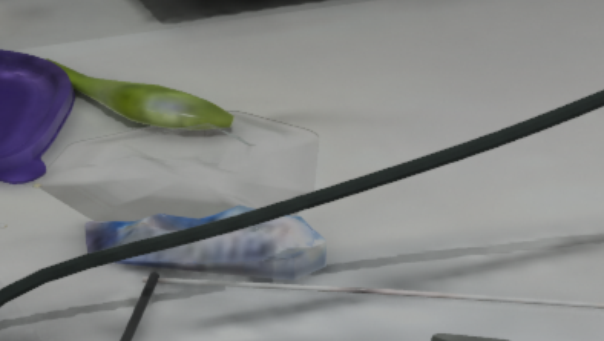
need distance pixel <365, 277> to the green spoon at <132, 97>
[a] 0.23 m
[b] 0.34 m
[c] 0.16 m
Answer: a
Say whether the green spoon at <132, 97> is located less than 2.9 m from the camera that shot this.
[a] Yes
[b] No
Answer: a
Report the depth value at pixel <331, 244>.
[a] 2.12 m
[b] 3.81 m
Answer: a
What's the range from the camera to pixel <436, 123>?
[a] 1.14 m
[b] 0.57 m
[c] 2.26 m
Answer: c
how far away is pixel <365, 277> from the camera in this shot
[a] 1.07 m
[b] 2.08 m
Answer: b
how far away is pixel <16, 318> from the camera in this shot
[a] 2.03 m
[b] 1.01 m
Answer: a
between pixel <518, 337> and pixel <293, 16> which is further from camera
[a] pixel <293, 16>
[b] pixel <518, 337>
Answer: a
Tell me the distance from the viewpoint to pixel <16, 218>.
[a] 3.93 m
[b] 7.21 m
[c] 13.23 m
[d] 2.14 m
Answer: d
